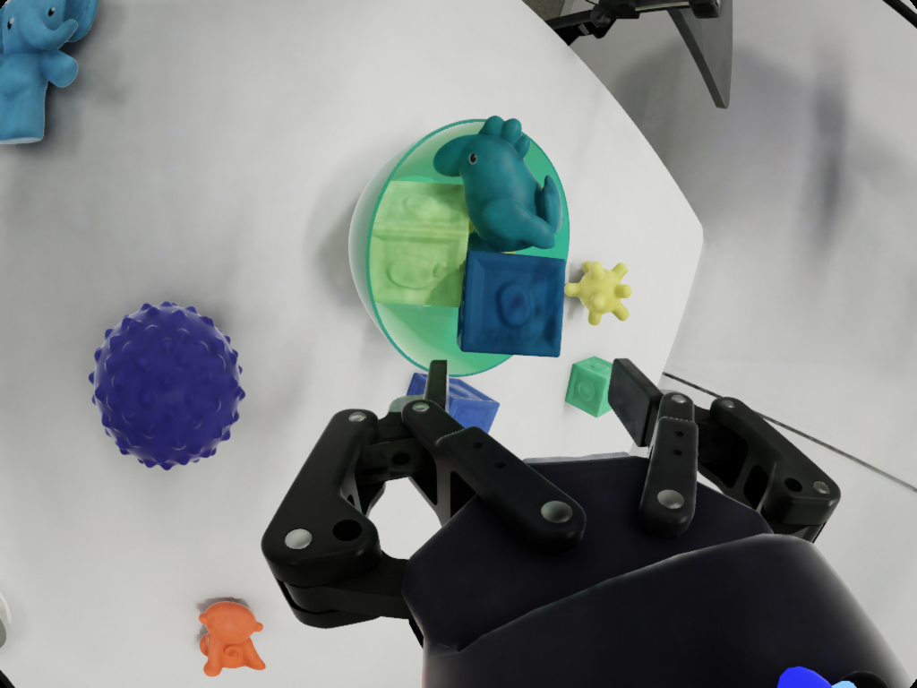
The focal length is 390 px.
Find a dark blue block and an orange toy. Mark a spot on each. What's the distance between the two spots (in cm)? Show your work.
Dark blue block: at (491, 313), depth ~ 20.5 cm
Orange toy: at (220, 644), depth ~ 23.4 cm
Gap in the image plane ~ 37.1 cm
Depth gap = 23.4 - 20.5 = 2.9 cm
Straight-line distance = sqrt(gap in the image plane**2 + depth gap**2) = sqrt(37.1**2 + 2.9**2) = 37.2 cm
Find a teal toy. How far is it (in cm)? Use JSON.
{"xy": [498, 168], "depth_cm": 18.2}
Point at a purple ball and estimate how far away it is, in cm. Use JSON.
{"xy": [163, 419], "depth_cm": 13.0}
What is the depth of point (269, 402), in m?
0.246
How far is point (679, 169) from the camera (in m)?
0.736
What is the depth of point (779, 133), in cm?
55.0
